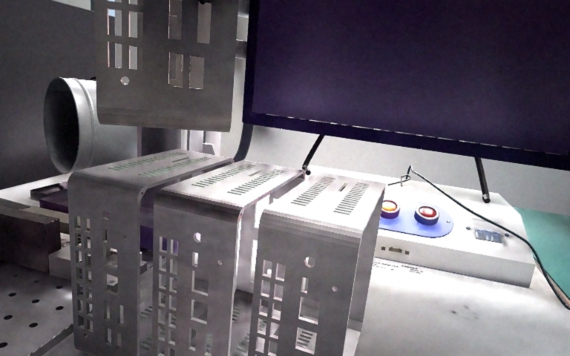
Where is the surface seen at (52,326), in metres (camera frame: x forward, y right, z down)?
(0.300, -0.182, 0.116)

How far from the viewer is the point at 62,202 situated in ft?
1.580

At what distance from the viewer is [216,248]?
223mm

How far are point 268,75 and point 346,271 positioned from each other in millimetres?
396

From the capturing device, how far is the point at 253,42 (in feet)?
1.757

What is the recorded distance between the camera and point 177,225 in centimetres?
22.9

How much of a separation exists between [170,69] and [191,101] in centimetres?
35.4

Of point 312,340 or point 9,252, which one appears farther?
point 9,252

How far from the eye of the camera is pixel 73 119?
684mm

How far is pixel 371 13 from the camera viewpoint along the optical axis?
484mm

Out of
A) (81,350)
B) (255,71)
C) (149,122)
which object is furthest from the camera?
(255,71)

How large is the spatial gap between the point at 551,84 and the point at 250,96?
1.234 feet

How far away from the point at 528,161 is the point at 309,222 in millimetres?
393

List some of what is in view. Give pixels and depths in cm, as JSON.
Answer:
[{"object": "blue button panel", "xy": [424, 225], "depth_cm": 50.4}, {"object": "long dark block", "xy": [23, 238], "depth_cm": 37.2}, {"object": "slotted metal housing", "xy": [180, 210], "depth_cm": 22.6}]

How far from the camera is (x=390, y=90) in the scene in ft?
1.642

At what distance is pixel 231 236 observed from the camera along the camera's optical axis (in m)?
0.218

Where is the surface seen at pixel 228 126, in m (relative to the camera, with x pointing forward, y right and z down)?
(0.177, -0.026, -0.024)

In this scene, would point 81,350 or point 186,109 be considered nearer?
point 186,109
